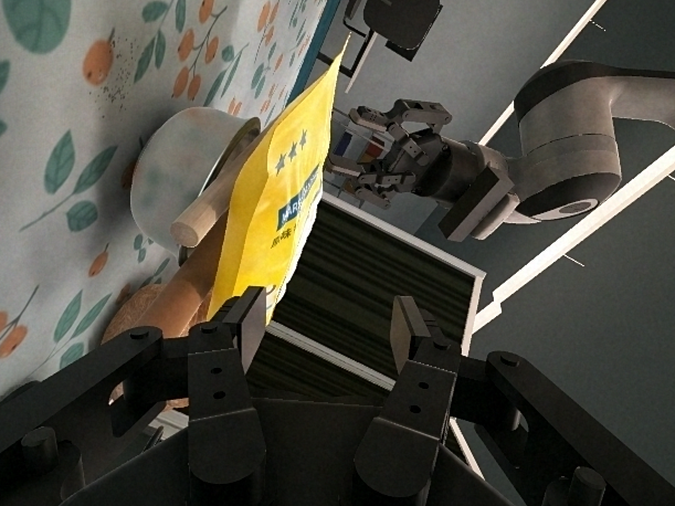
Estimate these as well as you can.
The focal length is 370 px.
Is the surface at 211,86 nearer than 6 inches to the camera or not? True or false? false
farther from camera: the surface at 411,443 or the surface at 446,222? That would be the surface at 446,222.
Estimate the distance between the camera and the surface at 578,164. Depth: 15.8 inches.
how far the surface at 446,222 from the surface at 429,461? Around 15.9 inches.
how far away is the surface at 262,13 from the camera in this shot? I'd say 14.5 inches.
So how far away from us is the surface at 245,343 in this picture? Its depth is about 5.0 inches.
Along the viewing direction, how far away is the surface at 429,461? Its depth is about 2.4 inches.
